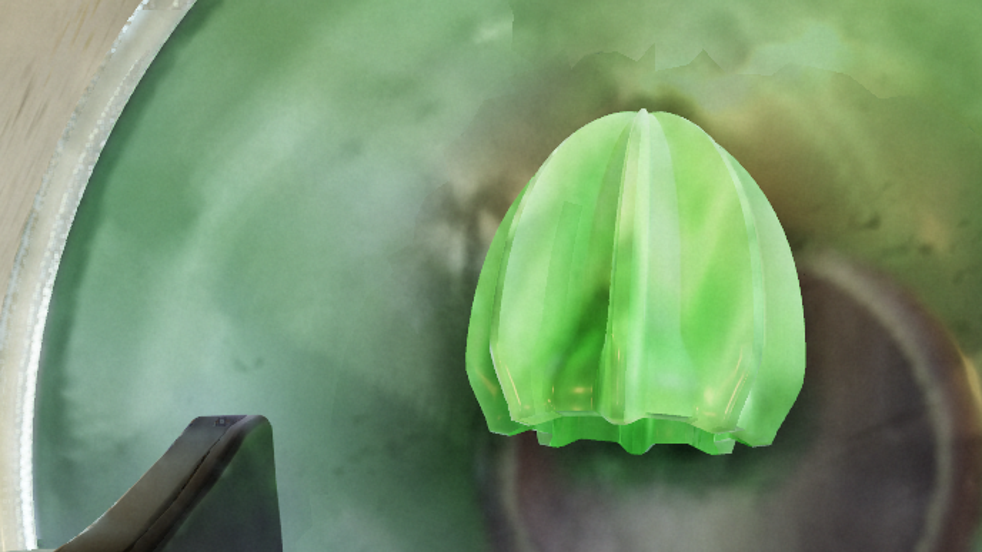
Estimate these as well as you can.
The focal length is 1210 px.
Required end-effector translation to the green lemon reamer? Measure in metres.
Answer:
0.007m right, 0.002m up and 0.071m forward, gripper frame.
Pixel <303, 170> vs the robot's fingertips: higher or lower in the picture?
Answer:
Pixel <303, 170> is higher in the picture.
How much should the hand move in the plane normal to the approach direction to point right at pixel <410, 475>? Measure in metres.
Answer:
Move 0.035m left and 0.037m down.
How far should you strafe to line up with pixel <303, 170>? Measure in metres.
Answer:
0.052m left or so.
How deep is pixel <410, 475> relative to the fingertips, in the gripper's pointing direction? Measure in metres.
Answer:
0.100m more.
